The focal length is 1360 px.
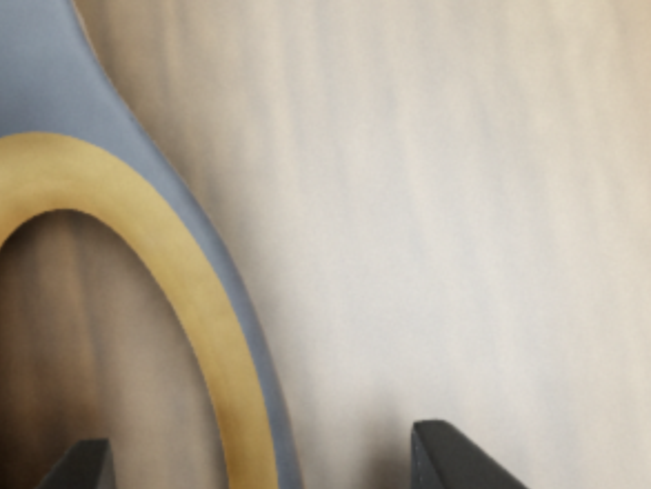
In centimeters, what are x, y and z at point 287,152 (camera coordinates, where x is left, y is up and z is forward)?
(0.4, 0.9, 13.3)

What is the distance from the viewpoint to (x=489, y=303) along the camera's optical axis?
133 mm

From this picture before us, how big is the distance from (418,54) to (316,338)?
2.9 centimetres

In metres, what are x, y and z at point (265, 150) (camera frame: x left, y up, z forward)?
(0.006, 0.009, 0.132)

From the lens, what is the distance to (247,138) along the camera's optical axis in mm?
132

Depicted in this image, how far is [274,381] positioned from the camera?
4.68 inches

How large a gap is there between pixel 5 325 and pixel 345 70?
4.1 cm

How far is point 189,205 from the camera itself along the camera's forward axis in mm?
119

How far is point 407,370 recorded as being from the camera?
0.432 feet

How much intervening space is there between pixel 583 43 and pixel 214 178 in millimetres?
38

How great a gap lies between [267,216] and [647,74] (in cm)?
3.9

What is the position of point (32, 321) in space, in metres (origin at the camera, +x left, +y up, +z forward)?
(0.028, -0.007, 0.130)

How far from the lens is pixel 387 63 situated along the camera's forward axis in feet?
0.439

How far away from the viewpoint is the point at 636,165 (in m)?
0.134

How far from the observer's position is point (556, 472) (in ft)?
0.432

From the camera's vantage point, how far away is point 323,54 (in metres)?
0.134
